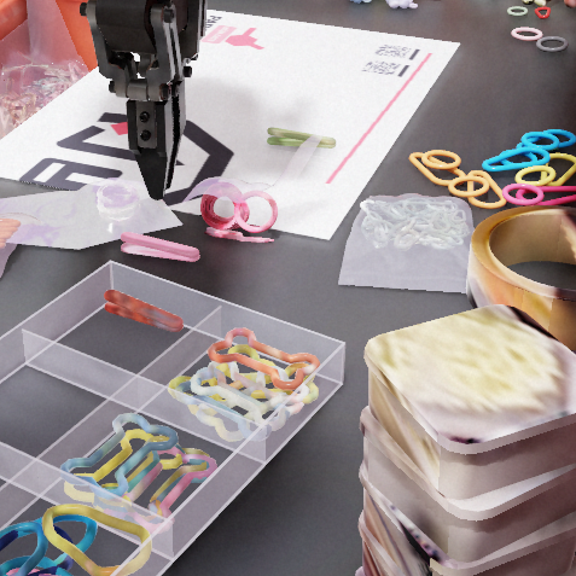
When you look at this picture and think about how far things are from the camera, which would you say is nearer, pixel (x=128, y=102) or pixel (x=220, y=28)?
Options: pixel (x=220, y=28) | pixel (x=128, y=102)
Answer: pixel (x=128, y=102)
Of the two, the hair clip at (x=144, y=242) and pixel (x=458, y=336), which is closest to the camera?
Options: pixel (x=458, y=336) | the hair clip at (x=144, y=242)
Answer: pixel (x=458, y=336)
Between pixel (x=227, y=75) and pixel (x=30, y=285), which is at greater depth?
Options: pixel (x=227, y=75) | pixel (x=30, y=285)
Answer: pixel (x=227, y=75)
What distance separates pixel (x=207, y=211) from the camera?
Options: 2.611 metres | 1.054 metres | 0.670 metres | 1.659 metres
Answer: 0.670 metres
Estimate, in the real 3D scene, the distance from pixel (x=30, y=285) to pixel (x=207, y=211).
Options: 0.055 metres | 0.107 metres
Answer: 0.107 metres
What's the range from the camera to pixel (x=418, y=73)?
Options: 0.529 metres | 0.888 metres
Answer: 0.888 metres
